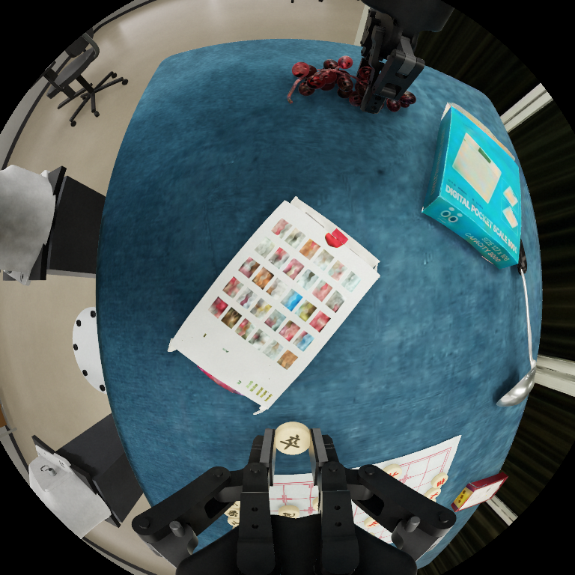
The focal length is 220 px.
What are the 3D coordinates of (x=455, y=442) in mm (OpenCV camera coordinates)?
(214, 198, 179)

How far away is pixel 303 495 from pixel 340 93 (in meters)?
0.45

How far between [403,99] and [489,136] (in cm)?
13.2

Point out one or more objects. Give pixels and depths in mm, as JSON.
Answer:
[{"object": "silver ladle", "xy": [511, 400], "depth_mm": 152}, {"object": "white box", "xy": [248, 303], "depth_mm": 163}, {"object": "blue box", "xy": [479, 176], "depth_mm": 154}]

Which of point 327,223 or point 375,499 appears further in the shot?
point 327,223

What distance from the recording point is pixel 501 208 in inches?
6.06

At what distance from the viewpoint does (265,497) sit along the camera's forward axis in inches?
2.52

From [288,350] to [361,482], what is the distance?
0.10 meters

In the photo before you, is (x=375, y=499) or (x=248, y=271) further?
(x=248, y=271)

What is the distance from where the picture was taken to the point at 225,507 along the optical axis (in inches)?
2.85

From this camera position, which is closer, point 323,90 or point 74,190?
point 323,90

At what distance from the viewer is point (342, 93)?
0.17 metres

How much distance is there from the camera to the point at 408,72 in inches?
3.78

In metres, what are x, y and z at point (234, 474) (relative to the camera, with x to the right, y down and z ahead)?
(-0.028, 0.097, 0.086)

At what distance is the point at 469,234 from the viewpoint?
173mm

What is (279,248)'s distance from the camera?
0.16 m

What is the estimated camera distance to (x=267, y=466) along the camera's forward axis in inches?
3.70

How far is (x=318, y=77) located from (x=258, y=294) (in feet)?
0.73
